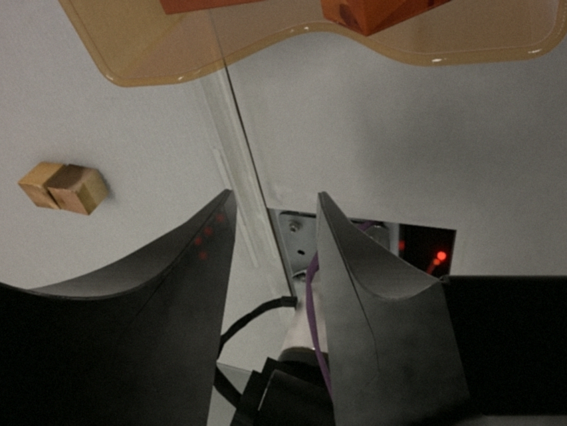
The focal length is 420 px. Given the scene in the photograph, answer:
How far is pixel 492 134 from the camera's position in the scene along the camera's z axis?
0.204 meters

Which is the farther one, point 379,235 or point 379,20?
point 379,235

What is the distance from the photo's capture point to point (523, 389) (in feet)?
0.095

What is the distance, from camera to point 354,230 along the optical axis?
10.4 centimetres

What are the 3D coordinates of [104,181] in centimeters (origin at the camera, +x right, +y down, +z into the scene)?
(-15.6, -2.8, 37.4)

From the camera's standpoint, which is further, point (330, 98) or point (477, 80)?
point (330, 98)

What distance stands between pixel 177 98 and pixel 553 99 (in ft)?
0.691

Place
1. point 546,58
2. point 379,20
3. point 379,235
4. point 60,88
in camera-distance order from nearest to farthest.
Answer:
point 379,20 → point 546,58 → point 379,235 → point 60,88

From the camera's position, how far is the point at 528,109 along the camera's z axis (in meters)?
0.189

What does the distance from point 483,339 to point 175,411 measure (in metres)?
0.078

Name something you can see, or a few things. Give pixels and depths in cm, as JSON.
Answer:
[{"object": "brown wood cube", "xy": [87, 188], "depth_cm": 35.7}]

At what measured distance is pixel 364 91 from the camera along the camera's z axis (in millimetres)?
212

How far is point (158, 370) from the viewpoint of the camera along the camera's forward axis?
7.9cm

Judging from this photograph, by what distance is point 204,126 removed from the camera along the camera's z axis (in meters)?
0.284

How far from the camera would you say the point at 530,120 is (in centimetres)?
19.2

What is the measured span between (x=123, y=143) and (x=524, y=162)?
272 millimetres

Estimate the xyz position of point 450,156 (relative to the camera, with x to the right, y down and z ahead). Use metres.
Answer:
(0.089, -0.030, 0.221)

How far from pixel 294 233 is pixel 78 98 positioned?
182mm
